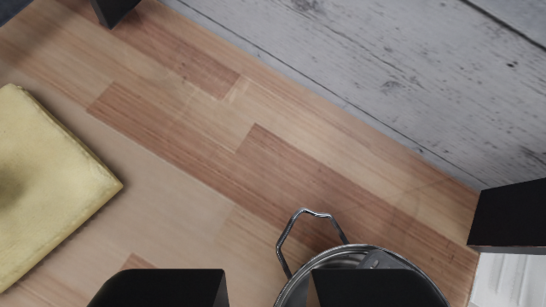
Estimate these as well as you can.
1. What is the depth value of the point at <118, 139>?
Maybe 19.4 cm.
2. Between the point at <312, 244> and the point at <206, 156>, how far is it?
About 9.6 cm.
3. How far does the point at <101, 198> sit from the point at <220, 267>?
Roughly 8.4 cm in a straight line.
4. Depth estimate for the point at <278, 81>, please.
About 22.9 cm from the camera.
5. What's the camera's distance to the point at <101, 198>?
Roughly 17.2 cm.
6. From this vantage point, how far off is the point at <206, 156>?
That's 20.1 cm.
